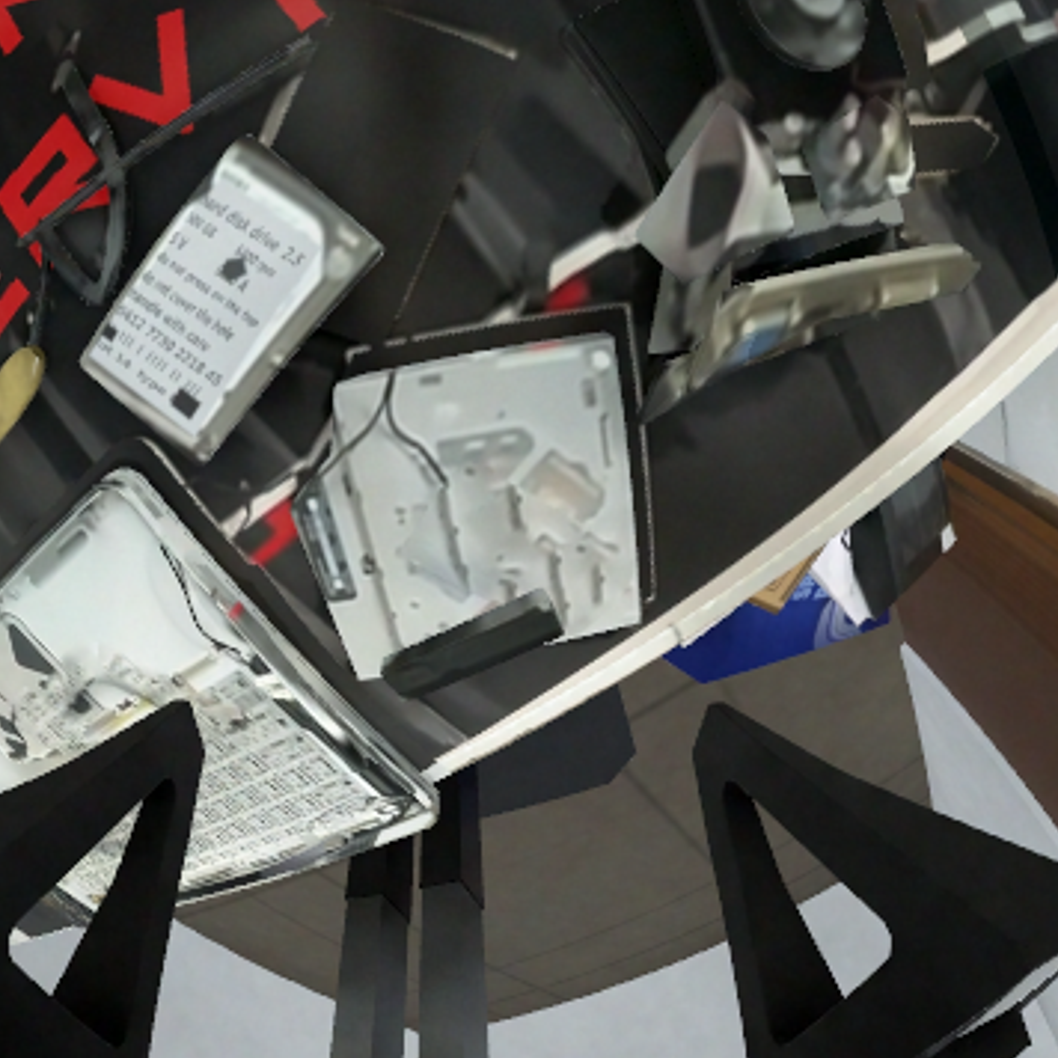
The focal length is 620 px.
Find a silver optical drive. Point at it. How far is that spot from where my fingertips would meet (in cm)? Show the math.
Where the fingertips would meet: pixel (450, 737), depth ≈ 10.6 cm
Silver optical drive: pixel (408, 491), depth ≈ 23.4 cm
Forward = object depth - fingertip depth = 23.4 - 10.6 = 12.8 cm
Right of the fingertips ≈ -1.5 cm
Down from the fingertips ≈ -5.0 cm
Distance = √(forward² + right² + down²) = √(12.8² + (-1.5)² + (-5.0)²) = 13.8 cm
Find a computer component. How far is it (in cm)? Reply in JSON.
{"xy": [839, 126], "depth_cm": 14.3}
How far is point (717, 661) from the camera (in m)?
0.90
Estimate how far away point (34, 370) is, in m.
0.21
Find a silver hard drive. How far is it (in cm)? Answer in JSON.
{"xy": [233, 263], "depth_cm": 19.6}
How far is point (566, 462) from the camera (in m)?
0.23
